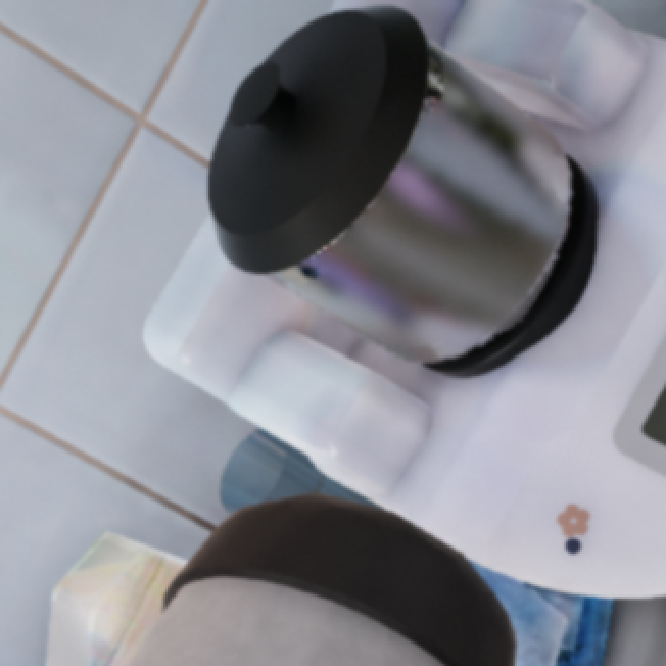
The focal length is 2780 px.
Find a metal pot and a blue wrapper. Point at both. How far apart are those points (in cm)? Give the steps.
Metal pot: pixel (444, 260), depth ≈ 150.4 cm
Blue wrapper: pixel (597, 613), depth ≈ 163.8 cm
Difference across the image ≈ 21.9 cm
Depth difference = 163.8 - 150.4 = 13.4 cm
Straight-line distance = √(difference across the image² + depth difference²) = √(21.9² + 13.4²) = 25.7 cm
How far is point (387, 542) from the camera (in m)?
0.768
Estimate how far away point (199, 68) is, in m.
1.778
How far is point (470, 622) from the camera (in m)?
0.771
